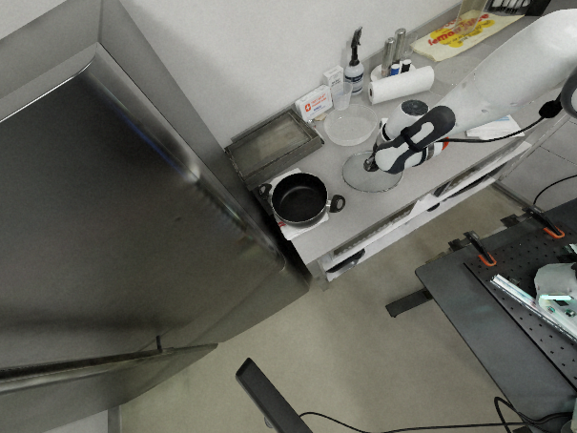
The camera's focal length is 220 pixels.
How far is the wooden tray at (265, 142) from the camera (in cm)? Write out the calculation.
True span ≈ 42.0 cm
Opposite edges: (235, 164), (300, 125)
Span in pixels = √((300 − 235)² + (164 − 125)²) = 76 px
Distance = focal length × true span ÷ span in pixels = 220 × 42.0 ÷ 76 = 121.6 cm
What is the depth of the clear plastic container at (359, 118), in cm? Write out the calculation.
True span ≈ 25.8 cm
Opposite edges: (332, 141), (367, 106)
Span in pixels = √((367 − 332)² + (141 − 106)²) = 49 px
Distance = focal length × true span ÷ span in pixels = 220 × 25.8 ÷ 49 = 115.8 cm
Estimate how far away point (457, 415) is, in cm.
116.5
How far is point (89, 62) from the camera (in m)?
0.229
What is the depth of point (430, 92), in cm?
113.2
